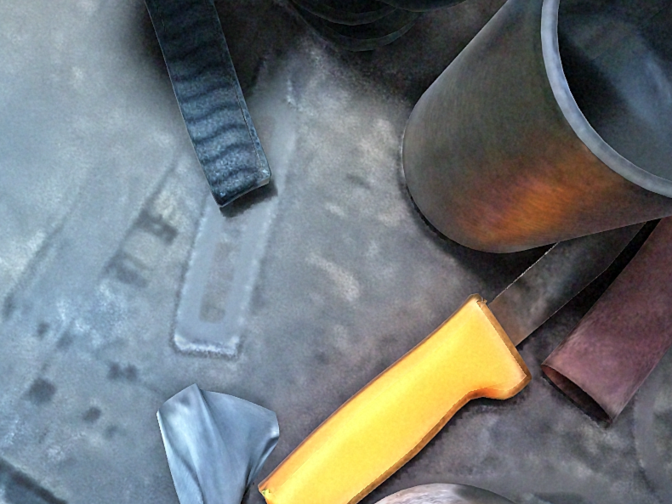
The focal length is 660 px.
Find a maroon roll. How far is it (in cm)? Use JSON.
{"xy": [646, 308], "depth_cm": 24.7}
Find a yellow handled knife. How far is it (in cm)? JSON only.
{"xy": [377, 435], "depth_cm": 24.4}
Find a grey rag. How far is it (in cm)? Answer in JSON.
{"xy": [217, 448], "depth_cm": 24.4}
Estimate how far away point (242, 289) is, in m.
0.259
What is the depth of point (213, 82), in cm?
24.1
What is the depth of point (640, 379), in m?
0.251
